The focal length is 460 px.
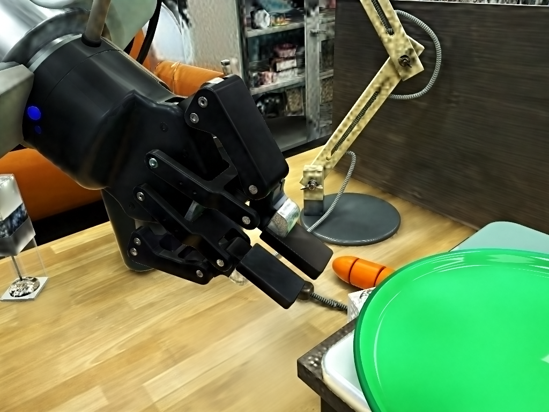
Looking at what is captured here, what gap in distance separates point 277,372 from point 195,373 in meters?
0.081

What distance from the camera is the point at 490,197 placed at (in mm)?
617

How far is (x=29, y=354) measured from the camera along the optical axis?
48.8cm

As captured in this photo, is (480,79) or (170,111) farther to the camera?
(480,79)

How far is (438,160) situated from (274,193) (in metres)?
0.498

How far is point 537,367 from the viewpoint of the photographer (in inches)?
8.40

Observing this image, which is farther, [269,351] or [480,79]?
[480,79]

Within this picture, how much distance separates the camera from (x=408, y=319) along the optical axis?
0.250 metres

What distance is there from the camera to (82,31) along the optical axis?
254 millimetres

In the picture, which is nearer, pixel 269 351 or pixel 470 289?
pixel 470 289

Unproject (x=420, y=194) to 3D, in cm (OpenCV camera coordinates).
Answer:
(22.5, -1.8, 70.9)

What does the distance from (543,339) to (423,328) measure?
5.6 cm

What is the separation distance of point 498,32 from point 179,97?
46.1 centimetres

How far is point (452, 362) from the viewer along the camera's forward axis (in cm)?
22.1

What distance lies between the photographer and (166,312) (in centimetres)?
53.4

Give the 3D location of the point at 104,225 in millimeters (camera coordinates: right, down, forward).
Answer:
(-266, 30, 721)

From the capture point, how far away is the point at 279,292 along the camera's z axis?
0.833 feet

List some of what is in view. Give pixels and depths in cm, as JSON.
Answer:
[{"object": "desk lamp", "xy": [405, 56], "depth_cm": 56.5}]
